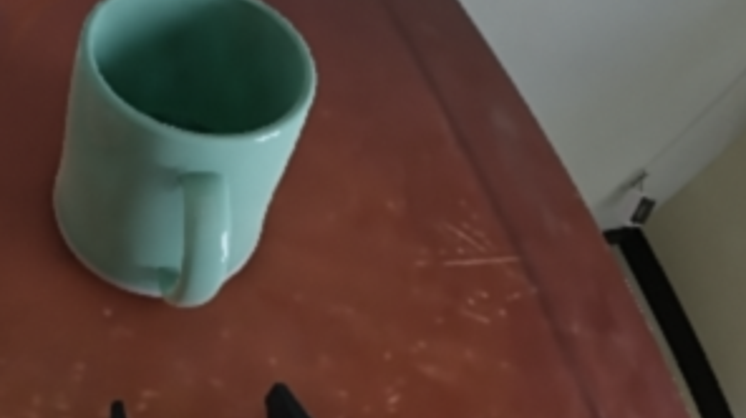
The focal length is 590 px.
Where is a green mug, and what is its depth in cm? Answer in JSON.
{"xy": [137, 180], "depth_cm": 18.8}
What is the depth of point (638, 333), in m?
0.337
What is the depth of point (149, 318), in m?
0.238
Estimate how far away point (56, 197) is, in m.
0.240
